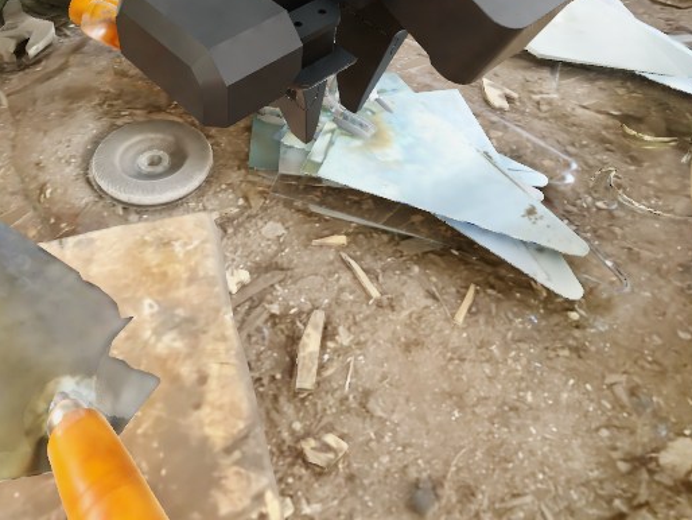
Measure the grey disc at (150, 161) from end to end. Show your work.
Actual size ≈ 9.5 cm
Edges: (92, 161), (212, 161)
Apparent size = 212 - 92 = 120 px
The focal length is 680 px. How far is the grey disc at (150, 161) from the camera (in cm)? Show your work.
Depth = focal length · actual size / apparent size = 680 · 9.5 / 120 = 53.8 cm
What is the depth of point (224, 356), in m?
0.35
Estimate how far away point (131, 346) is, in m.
0.36
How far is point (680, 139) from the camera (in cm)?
54.3
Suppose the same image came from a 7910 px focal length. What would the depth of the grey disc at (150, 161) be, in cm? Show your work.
Depth = focal length · actual size / apparent size = 7910 · 9.5 / 120 = 626.2 cm
